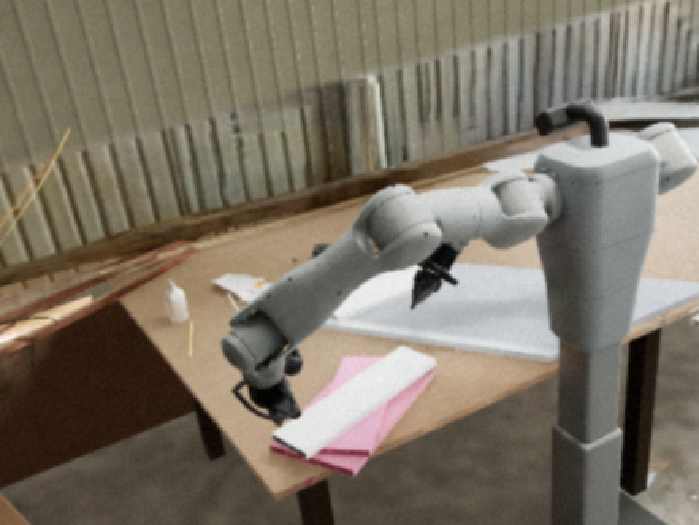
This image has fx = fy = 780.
which is nearer, the long white slab at pixel (387, 370) or the long red brown stick at pixel (187, 256)
(A) the long white slab
(B) the long red brown stick
(A) the long white slab
Determine the distance from the spot at (626, 498) to the long red brown stick at pixel (187, 256).
(A) 1.56m
(B) 0.71m
(C) 3.42m
(A) 1.56m
How far is the pink panel at pixel (401, 398) from where the picture was taken?
(A) 4.24m
(B) 1.08m
(C) 1.70m
(D) 2.69m
(C) 1.70m
